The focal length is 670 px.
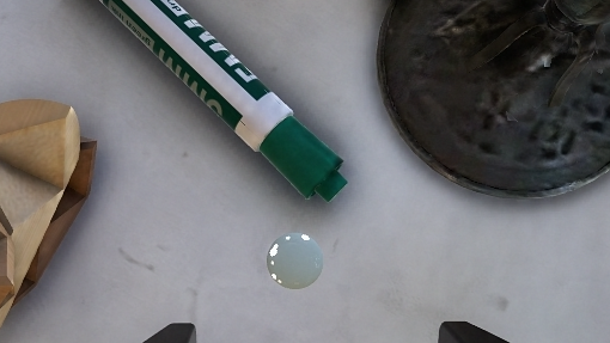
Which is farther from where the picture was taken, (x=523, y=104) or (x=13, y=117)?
(x=523, y=104)

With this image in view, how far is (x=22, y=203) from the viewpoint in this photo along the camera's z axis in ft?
0.58

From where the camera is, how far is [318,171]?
207 millimetres

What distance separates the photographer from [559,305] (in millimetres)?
221

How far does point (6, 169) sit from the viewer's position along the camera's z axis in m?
0.18

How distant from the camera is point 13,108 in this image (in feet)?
0.58

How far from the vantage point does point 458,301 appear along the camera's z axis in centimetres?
21.9

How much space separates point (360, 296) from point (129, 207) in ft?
0.27

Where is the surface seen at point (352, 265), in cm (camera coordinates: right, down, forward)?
(1.5, 3.1, 21.9)

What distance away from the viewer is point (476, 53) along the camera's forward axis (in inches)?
8.54

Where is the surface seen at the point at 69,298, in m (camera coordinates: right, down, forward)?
(-0.076, 0.041, 0.211)

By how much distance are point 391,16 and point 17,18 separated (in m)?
0.13

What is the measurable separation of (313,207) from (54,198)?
0.08 metres

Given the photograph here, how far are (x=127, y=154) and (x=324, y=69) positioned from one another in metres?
0.07

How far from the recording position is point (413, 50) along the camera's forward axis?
22.6 cm

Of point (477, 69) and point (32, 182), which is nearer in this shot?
point (32, 182)

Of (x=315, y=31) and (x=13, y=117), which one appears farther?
(x=315, y=31)
